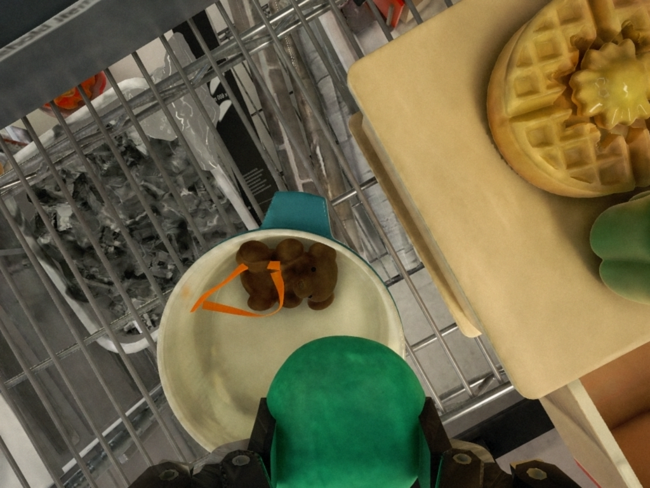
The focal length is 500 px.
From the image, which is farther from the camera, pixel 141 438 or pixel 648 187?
pixel 141 438

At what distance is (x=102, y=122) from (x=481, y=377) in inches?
11.44

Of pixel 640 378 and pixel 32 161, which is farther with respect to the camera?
pixel 32 161

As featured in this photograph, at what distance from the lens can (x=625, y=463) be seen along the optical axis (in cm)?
20.7

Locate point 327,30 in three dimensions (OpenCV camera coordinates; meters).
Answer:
(0.004, -0.297, 0.699)

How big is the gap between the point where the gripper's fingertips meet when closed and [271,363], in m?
0.125

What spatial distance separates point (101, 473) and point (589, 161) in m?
0.668

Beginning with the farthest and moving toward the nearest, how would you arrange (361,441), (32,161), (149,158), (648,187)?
(149,158), (32,161), (648,187), (361,441)

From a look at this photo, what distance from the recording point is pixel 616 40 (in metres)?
0.171

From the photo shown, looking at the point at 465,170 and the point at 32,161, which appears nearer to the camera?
the point at 465,170

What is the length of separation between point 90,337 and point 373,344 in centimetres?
21.6

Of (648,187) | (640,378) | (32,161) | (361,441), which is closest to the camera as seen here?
(361,441)

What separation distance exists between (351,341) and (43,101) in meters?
0.239

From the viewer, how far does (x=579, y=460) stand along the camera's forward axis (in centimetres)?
28.2

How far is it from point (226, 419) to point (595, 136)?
23.1 centimetres

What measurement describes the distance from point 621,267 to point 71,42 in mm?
239

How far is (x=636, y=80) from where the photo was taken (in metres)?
0.159

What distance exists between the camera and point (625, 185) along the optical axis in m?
0.169

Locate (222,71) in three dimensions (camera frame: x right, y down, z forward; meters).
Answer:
(-0.067, -0.113, 0.329)

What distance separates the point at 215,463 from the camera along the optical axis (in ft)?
0.488

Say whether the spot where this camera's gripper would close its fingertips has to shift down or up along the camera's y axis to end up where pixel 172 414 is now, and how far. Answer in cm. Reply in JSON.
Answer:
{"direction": "down", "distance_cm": 25.2}

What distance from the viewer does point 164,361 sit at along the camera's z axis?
254 mm

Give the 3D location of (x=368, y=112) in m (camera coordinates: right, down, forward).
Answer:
(0.017, -0.051, 0.193)

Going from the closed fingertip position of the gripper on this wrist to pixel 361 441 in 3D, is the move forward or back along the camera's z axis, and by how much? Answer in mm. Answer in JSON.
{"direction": "back", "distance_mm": 31}

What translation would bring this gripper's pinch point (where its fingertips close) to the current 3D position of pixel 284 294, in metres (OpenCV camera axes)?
(-0.031, -0.037, 0.098)

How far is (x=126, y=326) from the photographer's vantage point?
2.715 ft

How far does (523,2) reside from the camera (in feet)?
0.619
